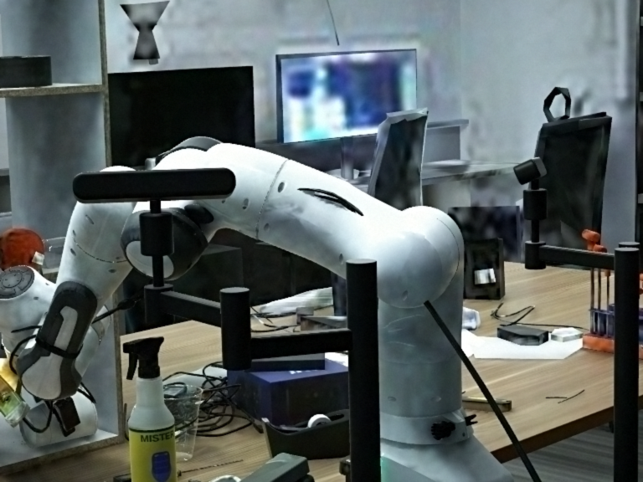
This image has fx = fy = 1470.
Answer this for the image: point (247, 398) closer to the camera than the spray bottle at (146, 468)?
A. Yes
B. No
Answer: B
Answer this for the image: point (311, 252) closer to the camera than point (100, 337)?
A. Yes
B. No
Answer: A
Answer this for the image: point (149, 418) closer to the camera than point (405, 443)?
A. No
B. Yes
Answer: A
Distance of point (269, 441) from the lens?
A. 3.81 metres
B. 2.39 metres
C. 1.50 metres
D. 0.94 metres
Answer: B
Please give distance of the spray bottle at (146, 468) from point (149, 418).
A. 0.07 metres
B. 0.04 metres
Answer: A
distance from point (42, 354) to point (311, 252)?
A. 0.32 metres
B. 0.51 metres
Answer: B
